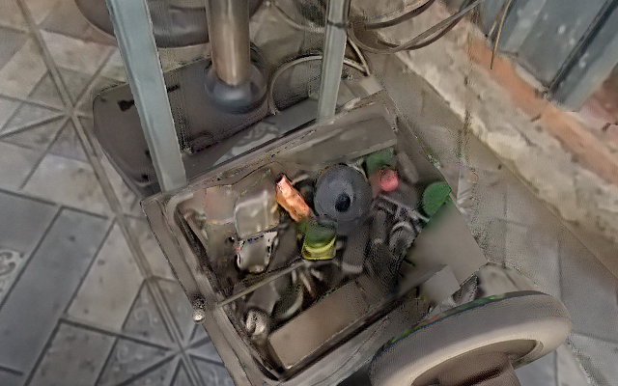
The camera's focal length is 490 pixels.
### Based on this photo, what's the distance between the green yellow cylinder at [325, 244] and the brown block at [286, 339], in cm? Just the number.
11.3

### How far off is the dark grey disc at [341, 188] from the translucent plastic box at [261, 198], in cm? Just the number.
10.0

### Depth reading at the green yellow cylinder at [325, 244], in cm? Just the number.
54.8

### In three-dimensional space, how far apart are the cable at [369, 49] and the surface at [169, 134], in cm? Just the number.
25.0

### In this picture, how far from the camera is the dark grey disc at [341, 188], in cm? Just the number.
59.7

